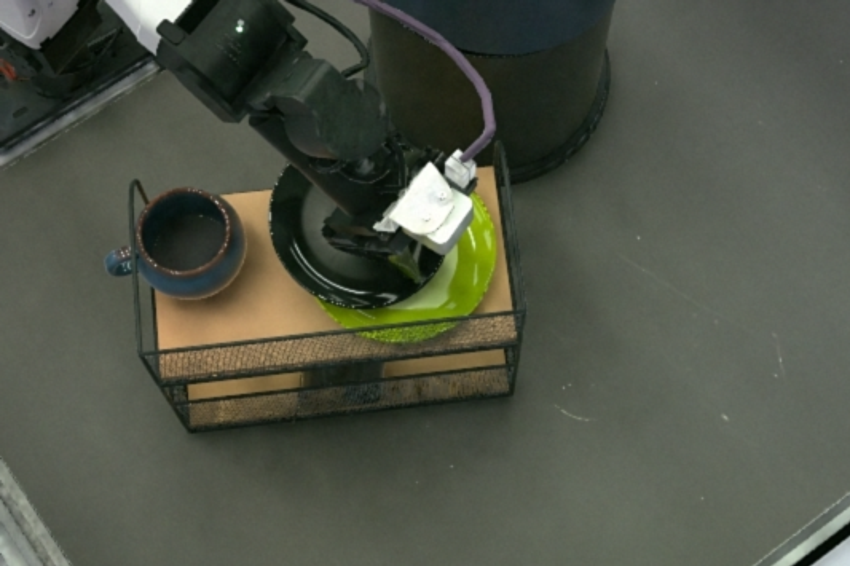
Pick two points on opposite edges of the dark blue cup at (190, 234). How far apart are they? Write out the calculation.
Physical span ≈ 8.9 cm
Edge pixels: (187, 186), (194, 299)
Span in the image = √((194 - 187)² + (299 - 186)²) = 113 px
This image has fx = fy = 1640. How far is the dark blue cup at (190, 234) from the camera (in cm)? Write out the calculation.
Depth = focal length · physical span / span in the image = 1640 · 8.9 / 113 = 129.2 cm
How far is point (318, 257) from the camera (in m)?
1.320
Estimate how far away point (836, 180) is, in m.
1.564
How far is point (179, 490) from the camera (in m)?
1.451
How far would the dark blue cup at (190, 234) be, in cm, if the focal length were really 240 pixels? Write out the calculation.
Depth = focal length · physical span / span in the image = 240 · 8.9 / 113 = 18.9 cm
